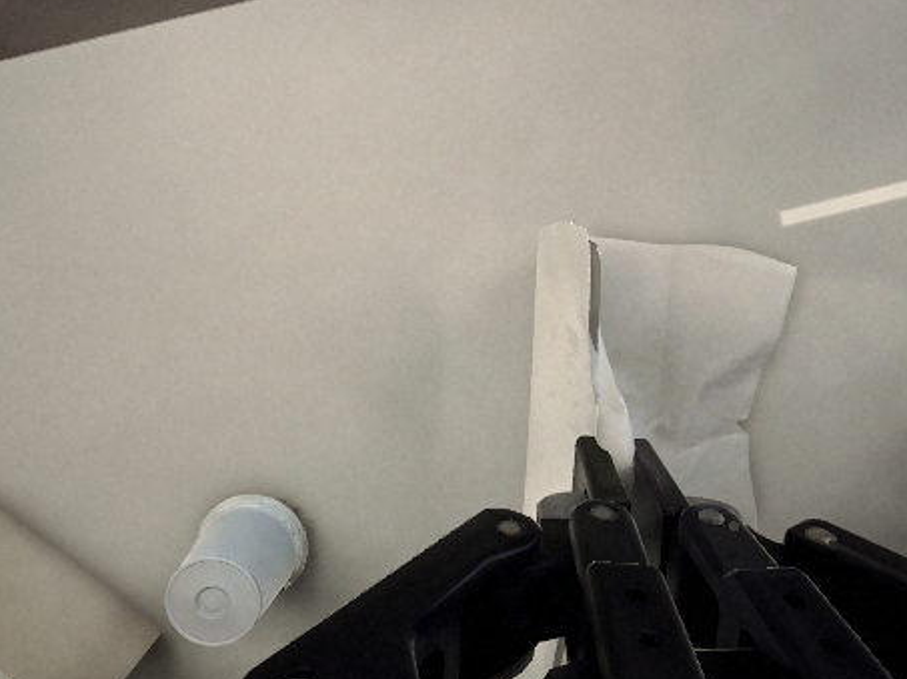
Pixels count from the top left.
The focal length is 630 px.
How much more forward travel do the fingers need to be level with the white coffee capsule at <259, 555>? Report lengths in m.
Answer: About 0.078 metres.
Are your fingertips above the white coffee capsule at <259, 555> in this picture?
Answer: Yes.
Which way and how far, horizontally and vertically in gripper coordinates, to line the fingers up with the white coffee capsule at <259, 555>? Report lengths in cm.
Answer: Left by 12.3 centimetres, down by 7.5 centimetres.
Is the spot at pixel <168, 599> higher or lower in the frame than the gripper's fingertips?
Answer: Lower.
